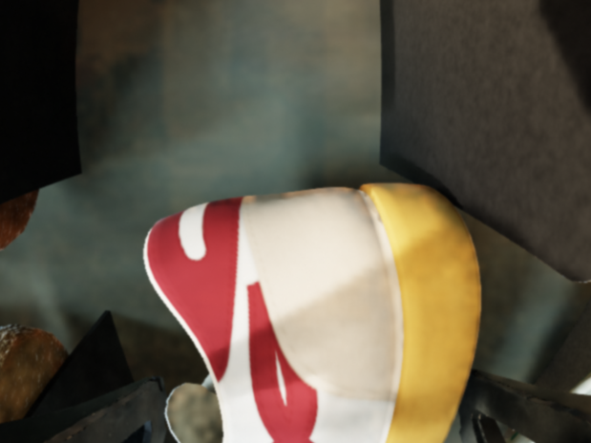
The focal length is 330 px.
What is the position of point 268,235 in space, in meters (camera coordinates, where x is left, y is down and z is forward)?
(0.006, 0.003, 0.075)

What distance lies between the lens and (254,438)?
0.066m

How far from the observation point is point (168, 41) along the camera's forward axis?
0.135 meters

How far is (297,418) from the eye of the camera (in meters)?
0.065

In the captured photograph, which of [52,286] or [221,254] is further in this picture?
[52,286]

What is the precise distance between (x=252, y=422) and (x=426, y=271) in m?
0.052

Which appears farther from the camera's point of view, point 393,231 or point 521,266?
point 521,266

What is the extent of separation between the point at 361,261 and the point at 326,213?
16 millimetres

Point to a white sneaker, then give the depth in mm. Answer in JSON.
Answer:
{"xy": [311, 361], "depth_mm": 64}

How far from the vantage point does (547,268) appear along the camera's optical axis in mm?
180

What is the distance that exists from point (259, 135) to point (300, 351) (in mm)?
112

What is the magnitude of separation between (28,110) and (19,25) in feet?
0.129

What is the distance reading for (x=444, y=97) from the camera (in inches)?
3.27

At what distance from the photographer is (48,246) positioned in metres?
0.166

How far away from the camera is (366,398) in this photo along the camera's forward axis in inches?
2.53

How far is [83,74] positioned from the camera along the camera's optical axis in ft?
0.448

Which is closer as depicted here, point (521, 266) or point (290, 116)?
point (290, 116)

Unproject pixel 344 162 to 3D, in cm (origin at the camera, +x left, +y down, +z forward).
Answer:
(-2.4, -2.9, 15.6)
